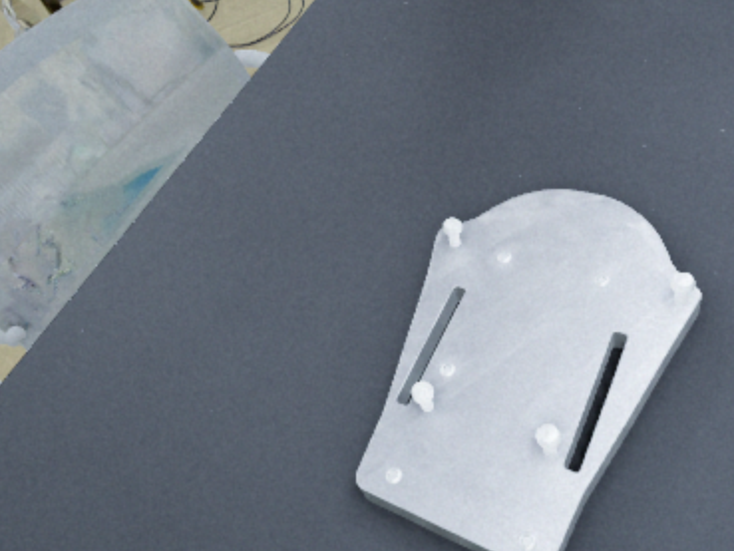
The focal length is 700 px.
Q: The spot at pixel (84,305) or the spot at pixel (715,474), farther from camera?
A: spot at pixel (84,305)
Q: Roughly how far is the spot at pixel (709,444) from the spot at pixel (26,406) in the actual scene, in centimeters? Number only.
A: 50.5
Q: Estimate the distance between the camera and the spot at pixel (269,255). (in centimeters) Number only.
A: 61.3
Q: What's the camera's distance to the spot at pixel (458,474), in centimeters? Number only.
A: 43.9
Q: How much farther from the camera is the spot at pixel (26,406) than the spot at pixel (709,444), in centimeters? Number only.
A: 13.6
